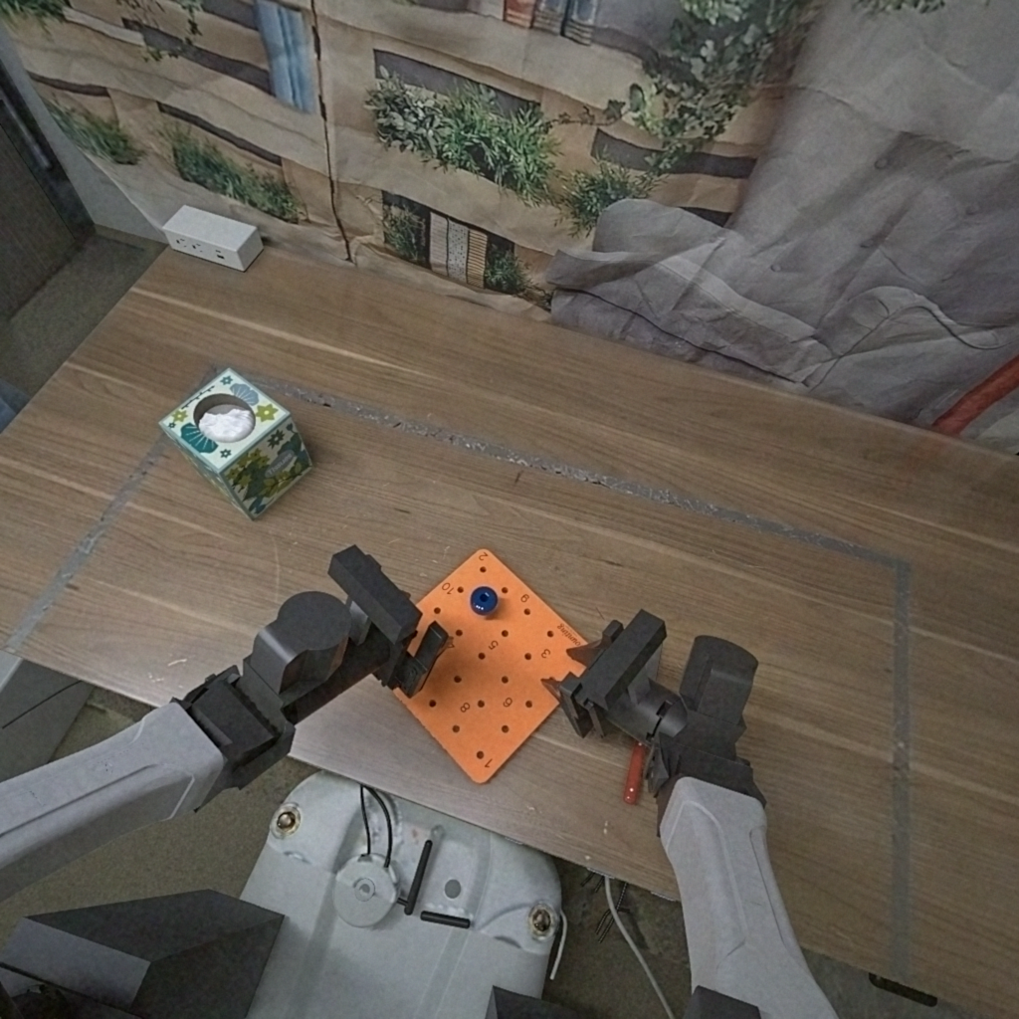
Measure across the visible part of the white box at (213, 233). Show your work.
Actual span ~ 7.6 cm
Edges: (206, 260), (219, 216)
Span in pixels = sqrt((219 - 206)**2 + (260 - 216)**2) = 46 px
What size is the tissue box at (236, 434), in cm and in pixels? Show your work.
Actual span ~ 16.4 cm
Edges: (198, 391), (286, 491)
Span in pixels = sqrt((286 - 198)**2 + (491 - 391)**2) = 133 px
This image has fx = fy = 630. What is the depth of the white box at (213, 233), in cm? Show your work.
Depth = focal length * actual span / span in pixels = 630 * 7.6 / 46 = 104.1 cm
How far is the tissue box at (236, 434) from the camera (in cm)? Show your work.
Depth = focal length * actual span / span in pixels = 630 * 16.4 / 133 = 77.7 cm
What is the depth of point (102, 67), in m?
0.888
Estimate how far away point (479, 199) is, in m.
0.857
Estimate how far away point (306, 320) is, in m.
1.011
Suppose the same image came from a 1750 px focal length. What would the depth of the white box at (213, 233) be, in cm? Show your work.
Depth = focal length * actual span / span in pixels = 1750 * 7.6 / 46 = 289.1 cm
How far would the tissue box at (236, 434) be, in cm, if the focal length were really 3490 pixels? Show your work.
Depth = focal length * actual span / span in pixels = 3490 * 16.4 / 133 = 430.3 cm
